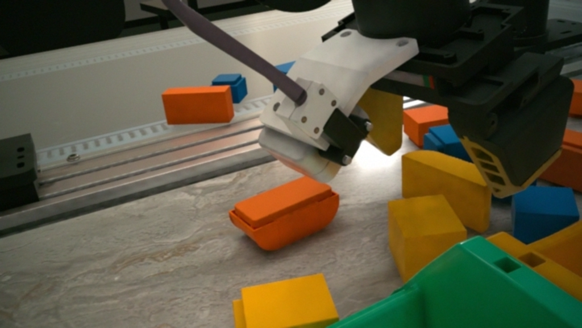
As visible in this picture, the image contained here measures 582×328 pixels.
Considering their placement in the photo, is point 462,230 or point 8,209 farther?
point 8,209

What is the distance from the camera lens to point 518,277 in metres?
0.166

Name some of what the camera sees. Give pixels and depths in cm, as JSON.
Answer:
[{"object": "orange toy brick", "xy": [216, 108], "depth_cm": 52.8}]

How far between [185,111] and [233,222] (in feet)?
0.712

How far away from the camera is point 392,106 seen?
14.10 inches

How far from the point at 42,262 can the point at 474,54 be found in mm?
282

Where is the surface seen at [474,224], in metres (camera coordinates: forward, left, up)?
(0.331, -0.110, -0.036)

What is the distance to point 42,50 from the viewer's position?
190.7cm

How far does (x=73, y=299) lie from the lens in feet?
1.022

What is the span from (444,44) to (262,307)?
0.489ft

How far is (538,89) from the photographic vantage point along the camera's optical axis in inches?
10.30

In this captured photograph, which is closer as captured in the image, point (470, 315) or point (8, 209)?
point (470, 315)

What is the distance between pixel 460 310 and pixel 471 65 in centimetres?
10.9

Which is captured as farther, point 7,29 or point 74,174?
point 7,29

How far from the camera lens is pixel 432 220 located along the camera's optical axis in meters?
0.289

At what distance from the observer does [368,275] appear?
0.304 m

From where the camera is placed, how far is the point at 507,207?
0.353 m

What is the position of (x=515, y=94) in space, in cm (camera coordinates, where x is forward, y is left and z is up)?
(25.6, -10.4, 3.2)
